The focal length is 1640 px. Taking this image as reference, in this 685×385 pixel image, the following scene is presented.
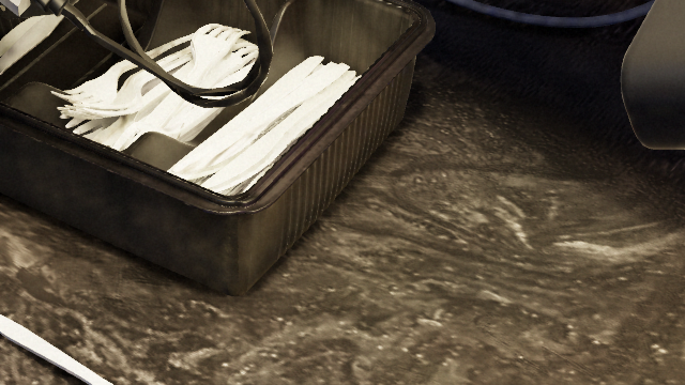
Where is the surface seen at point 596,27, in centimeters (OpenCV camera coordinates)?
(18.0, -11.7, 115.9)

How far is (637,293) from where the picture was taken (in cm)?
95.7

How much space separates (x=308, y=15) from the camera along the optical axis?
1.06m

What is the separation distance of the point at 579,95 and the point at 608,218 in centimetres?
12.3

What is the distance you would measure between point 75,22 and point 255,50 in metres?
0.25

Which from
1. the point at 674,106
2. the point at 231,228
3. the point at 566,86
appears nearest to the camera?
the point at 674,106

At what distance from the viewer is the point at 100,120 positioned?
1.03 metres

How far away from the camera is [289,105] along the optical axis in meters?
1.02

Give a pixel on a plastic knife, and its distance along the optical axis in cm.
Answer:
(301,94), 103.7 cm

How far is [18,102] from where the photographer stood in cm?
96.4

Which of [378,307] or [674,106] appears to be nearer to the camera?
[674,106]

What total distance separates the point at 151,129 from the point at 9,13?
11.6 cm

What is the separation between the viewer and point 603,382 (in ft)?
2.96

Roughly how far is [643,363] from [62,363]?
0.32 metres

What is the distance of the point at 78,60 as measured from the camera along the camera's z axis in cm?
110.6

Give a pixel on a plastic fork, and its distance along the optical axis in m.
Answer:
[204,52], 1.060 m

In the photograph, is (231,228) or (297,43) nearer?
(231,228)

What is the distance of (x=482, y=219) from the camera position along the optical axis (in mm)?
1001

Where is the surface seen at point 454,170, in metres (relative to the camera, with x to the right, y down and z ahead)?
(0.071, -0.014, 1.036)
